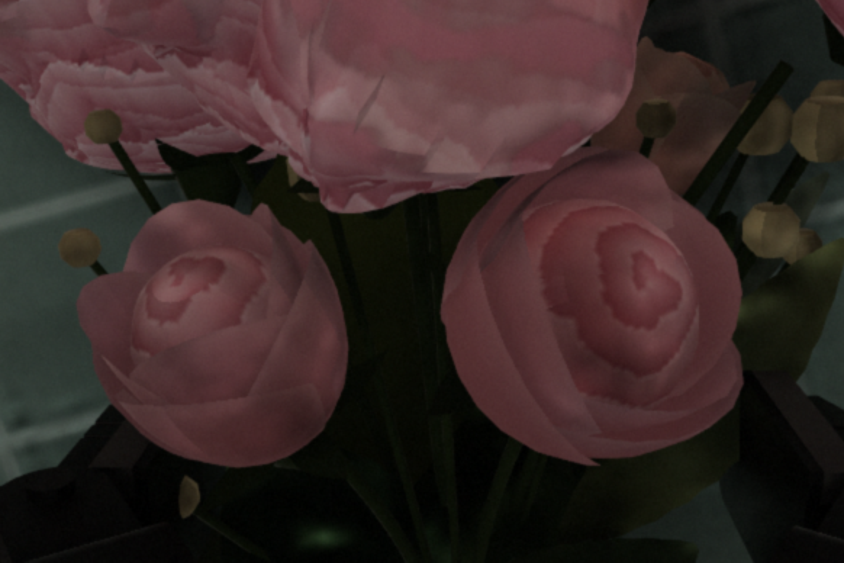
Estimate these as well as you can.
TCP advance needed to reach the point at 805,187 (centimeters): 2.0
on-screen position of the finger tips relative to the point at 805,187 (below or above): below
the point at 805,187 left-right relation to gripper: right
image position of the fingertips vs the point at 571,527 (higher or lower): higher
